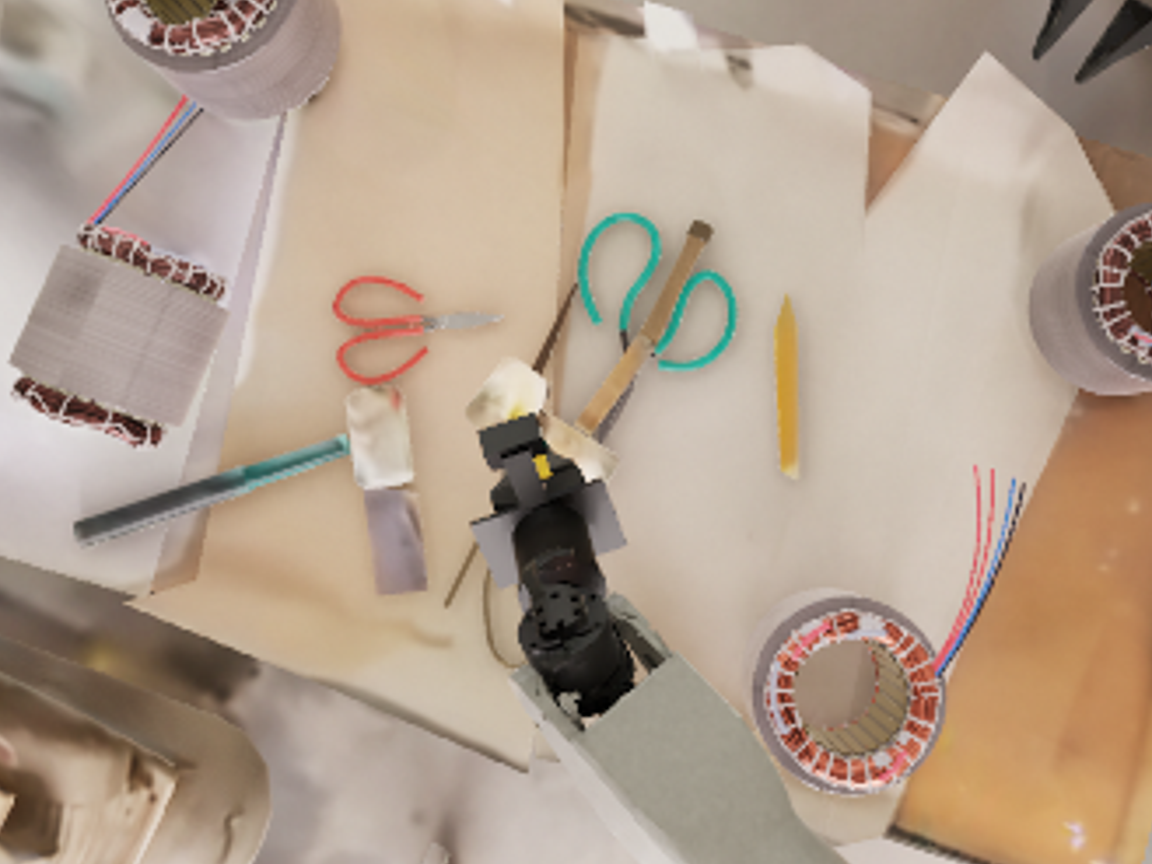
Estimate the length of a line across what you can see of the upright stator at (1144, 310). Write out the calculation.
True size ~ 14.8 cm
Endpoints: (1144, 202), (1144, 390)
Apparent size = 390 - 202 = 188 px
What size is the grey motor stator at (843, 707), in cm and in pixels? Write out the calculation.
True size ~ 14.5 cm
Endpoints: (843, 592), (843, 794)
Apparent size = 794 - 592 = 202 px
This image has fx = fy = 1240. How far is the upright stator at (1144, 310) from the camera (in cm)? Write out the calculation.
Depth = focal length * true size / apparent size = 1240 * 14.8 / 188 = 97.6 cm
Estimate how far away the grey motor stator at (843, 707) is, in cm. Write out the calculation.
Depth = focal length * true size / apparent size = 1240 * 14.5 / 202 = 89.0 cm
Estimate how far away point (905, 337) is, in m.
1.089
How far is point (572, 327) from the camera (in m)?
1.108
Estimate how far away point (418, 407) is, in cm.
109.9
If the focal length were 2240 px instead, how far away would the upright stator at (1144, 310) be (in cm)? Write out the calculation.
Depth = focal length * true size / apparent size = 2240 * 14.8 / 188 = 176.3 cm
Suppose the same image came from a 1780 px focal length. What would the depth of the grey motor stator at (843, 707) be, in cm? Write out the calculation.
Depth = focal length * true size / apparent size = 1780 * 14.5 / 202 = 127.8 cm
